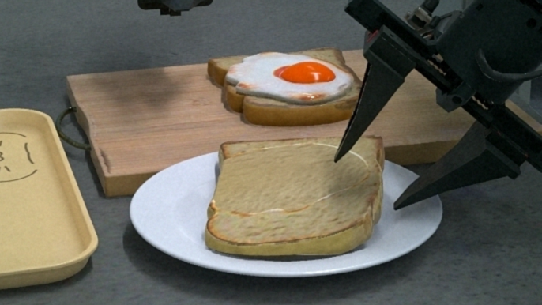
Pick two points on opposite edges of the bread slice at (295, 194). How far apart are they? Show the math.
Physical span ≈ 11.0 cm
Edge pixels: (213, 194), (383, 194)
Span in the image = 383 − 213 = 170 px
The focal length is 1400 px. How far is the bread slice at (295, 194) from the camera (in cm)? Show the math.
Distance = focal length × physical span ÷ span in the image = 1400 × 11.0 ÷ 170 = 90.6 cm
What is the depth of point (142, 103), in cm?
111.5
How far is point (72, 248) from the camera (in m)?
0.90
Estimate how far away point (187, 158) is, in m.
1.00
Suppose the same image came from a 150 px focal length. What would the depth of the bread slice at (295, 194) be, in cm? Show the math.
Distance = focal length × physical span ÷ span in the image = 150 × 11.0 ÷ 170 = 9.7 cm
